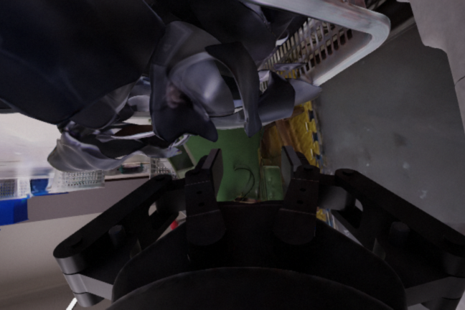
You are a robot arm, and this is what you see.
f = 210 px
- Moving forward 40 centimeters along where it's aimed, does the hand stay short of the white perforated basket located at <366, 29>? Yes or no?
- No
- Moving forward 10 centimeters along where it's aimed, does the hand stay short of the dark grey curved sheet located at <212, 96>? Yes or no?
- Yes
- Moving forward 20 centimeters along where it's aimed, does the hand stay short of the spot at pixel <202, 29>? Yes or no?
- No
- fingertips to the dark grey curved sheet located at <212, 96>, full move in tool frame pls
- You'd move 0.06 meters to the left, 0.03 meters up and 0.16 meters forward.
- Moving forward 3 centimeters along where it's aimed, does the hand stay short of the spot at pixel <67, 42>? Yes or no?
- Yes
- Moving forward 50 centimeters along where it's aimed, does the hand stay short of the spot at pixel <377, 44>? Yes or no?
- No
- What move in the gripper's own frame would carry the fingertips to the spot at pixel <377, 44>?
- The hand-frame displacement from the fingertips to the spot at pixel <377, 44> is 0.17 meters to the right, 0.09 meters up and 0.20 meters forward.
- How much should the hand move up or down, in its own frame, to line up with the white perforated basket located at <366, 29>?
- The TCP, moving up or down in the tool frame to center on the white perforated basket located at <366, 29>, needs to go 0.11 meters up.
